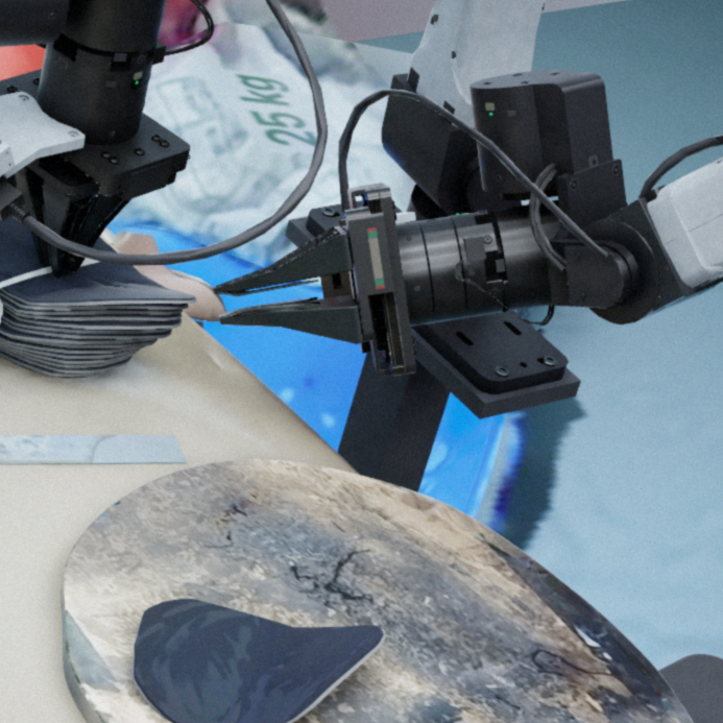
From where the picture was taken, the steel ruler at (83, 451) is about one hundred thirty-four centimetres away.
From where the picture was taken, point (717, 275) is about one hundred twenty-six centimetres away.
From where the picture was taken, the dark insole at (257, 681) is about one hundred nineteen centimetres away.
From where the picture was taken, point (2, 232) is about one hundred thirty-nine centimetres away.
